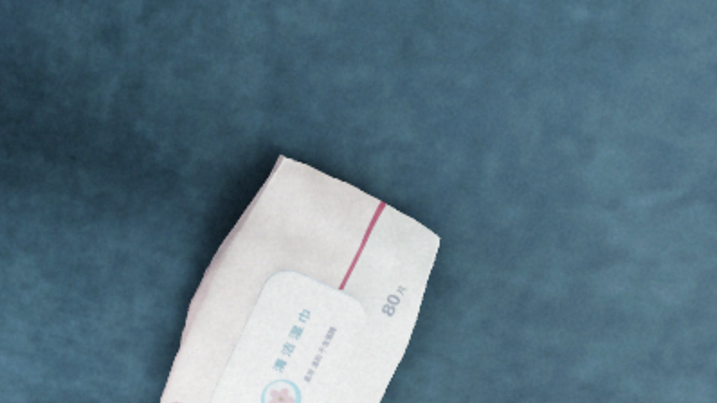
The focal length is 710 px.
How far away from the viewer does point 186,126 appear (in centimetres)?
35.0

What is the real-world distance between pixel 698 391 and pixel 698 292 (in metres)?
0.059

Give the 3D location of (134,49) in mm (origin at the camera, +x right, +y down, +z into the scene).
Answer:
(-104, -70, 343)

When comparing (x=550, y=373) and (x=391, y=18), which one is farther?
(x=550, y=373)

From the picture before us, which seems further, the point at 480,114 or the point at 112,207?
the point at 112,207

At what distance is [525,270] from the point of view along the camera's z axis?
0.358 m

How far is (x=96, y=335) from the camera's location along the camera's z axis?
1.250 ft

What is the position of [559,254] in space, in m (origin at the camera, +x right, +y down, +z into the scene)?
(0.103, 0.027, 0.354)

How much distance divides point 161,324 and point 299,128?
0.129 metres

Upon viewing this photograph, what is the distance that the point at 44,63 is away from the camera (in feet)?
1.138

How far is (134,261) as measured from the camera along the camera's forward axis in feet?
1.211

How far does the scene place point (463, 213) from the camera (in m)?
0.352

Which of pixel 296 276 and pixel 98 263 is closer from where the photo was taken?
pixel 296 276

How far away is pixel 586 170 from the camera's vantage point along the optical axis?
1.125 feet

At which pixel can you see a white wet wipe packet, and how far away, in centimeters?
(269,310), 34.2 centimeters

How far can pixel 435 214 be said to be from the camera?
353 millimetres

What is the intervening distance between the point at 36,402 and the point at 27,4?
207 mm

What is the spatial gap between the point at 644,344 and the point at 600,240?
0.214 feet
